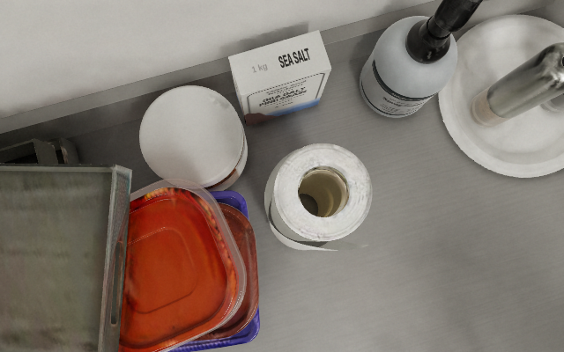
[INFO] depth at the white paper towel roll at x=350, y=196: 480 mm.
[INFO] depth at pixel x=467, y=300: 746 mm.
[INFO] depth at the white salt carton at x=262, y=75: 601 mm.
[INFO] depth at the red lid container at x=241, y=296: 545 mm.
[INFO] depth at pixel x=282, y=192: 479 mm.
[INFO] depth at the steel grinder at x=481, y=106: 727 mm.
